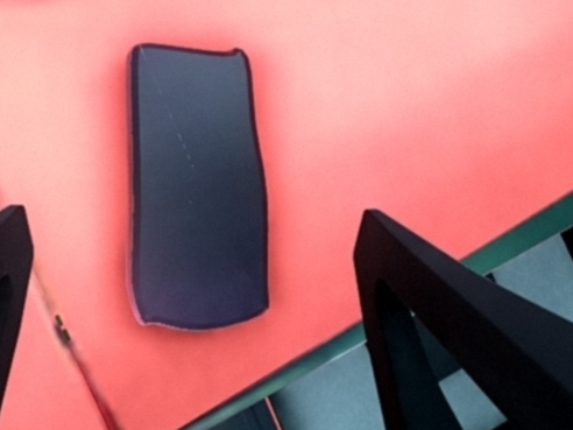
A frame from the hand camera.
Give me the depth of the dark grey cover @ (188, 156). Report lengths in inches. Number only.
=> 6.2
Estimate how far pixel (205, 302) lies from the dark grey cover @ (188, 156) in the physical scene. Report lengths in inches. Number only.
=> 1.7
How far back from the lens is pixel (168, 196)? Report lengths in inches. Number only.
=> 6.2
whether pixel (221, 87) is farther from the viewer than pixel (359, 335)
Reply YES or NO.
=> NO
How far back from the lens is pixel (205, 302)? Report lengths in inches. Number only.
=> 6.3
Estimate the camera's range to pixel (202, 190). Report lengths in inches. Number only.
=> 6.3
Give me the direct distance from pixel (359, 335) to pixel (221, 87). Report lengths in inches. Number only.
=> 3.8
